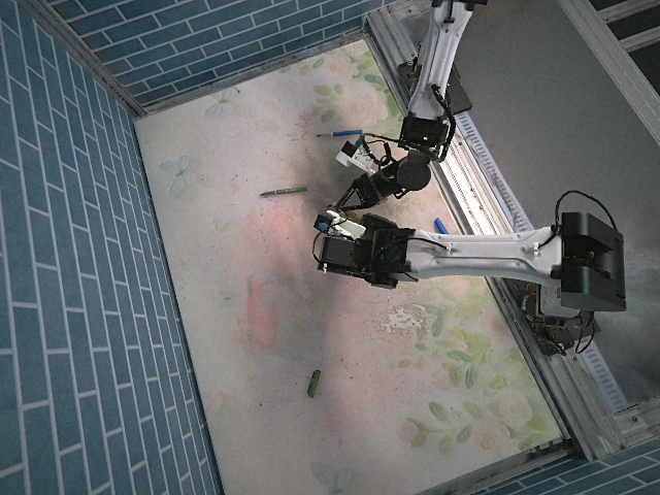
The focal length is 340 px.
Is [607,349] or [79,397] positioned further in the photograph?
[607,349]

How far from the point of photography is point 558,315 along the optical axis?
0.603 meters

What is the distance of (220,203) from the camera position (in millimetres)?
889

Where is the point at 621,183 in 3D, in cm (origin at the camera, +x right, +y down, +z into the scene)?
(71.2, -15.7, 83.1)

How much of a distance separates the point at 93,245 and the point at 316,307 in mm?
462

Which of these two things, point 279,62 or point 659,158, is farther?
point 279,62

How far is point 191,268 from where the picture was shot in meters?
0.851

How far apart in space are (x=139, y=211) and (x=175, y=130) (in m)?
0.272

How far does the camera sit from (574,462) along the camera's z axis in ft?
2.337

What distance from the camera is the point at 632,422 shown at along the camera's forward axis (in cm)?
70.8

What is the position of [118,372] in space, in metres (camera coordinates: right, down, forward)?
(-0.350, 0.207, 0.561)

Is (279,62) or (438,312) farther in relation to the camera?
(279,62)

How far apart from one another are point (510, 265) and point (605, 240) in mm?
105

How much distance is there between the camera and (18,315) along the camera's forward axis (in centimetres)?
42.5

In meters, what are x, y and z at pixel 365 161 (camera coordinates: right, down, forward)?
(0.076, -0.183, 0.724)

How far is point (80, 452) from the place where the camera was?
0.444 metres

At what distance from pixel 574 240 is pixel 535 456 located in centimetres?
58.2

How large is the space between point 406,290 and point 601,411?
467 mm

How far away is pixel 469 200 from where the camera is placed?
33.30 inches

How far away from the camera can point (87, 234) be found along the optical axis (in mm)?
608

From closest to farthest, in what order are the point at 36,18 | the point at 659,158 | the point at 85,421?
1. the point at 85,421
2. the point at 36,18
3. the point at 659,158

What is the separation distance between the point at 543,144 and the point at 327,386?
803mm

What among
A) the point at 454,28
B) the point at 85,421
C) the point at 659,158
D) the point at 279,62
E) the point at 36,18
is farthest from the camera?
the point at 279,62
